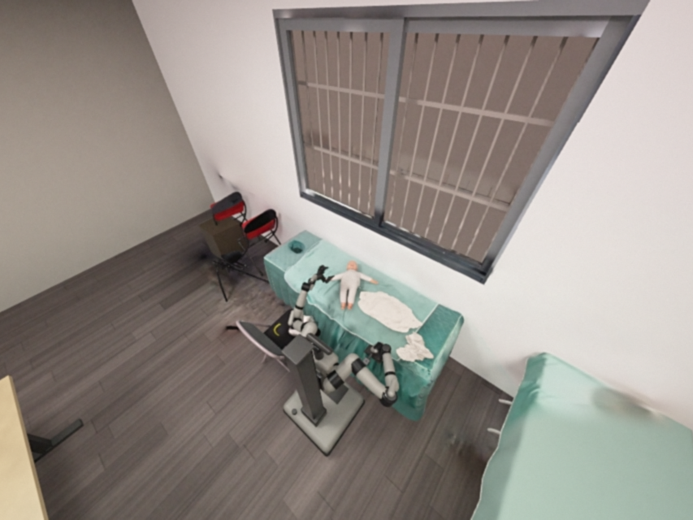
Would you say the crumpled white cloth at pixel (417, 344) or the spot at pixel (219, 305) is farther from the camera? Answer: The spot at pixel (219, 305).
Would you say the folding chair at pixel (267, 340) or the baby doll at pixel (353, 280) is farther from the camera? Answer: The baby doll.
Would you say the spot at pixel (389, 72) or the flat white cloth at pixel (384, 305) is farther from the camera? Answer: The flat white cloth at pixel (384, 305).
